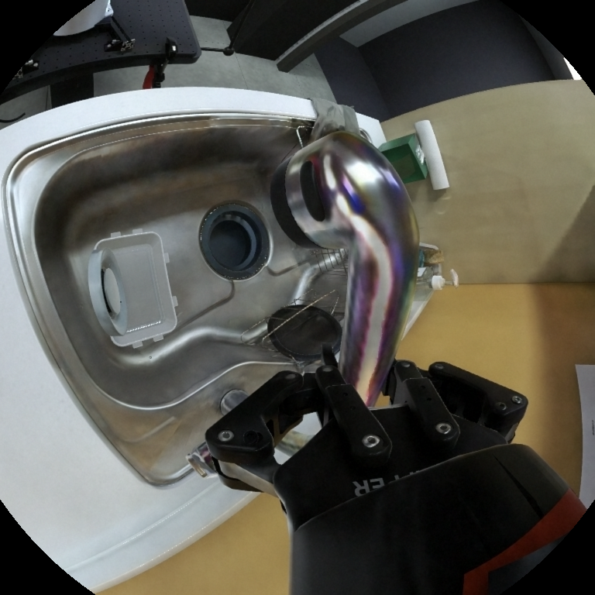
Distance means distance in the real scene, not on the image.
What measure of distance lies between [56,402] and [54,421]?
0.091ft

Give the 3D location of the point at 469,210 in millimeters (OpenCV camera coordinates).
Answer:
(537, -273, 613)

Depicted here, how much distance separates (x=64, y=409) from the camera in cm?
17.7

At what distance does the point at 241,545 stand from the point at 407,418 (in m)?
0.33

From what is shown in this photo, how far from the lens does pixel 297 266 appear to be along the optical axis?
688 mm

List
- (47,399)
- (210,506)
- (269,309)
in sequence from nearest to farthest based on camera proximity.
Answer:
1. (47,399)
2. (210,506)
3. (269,309)

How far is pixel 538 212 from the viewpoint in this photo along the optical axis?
447 millimetres

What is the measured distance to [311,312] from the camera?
55.6cm

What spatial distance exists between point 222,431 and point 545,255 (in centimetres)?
89.0

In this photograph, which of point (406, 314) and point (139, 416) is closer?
point (406, 314)

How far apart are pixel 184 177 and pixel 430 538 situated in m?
0.58

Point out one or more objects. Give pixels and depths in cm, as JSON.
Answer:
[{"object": "white paper towel roll", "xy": [442, 180], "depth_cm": 59.2}, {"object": "round sink drain cover", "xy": [104, 309], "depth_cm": 25.9}]

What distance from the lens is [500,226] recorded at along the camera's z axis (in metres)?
0.56

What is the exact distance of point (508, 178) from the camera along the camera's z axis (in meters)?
0.48

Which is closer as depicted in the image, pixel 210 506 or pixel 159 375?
pixel 210 506

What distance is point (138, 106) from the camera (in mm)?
222

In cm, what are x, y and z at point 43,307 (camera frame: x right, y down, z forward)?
(-29.1, 1.1, 17.7)

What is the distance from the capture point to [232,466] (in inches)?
2.74
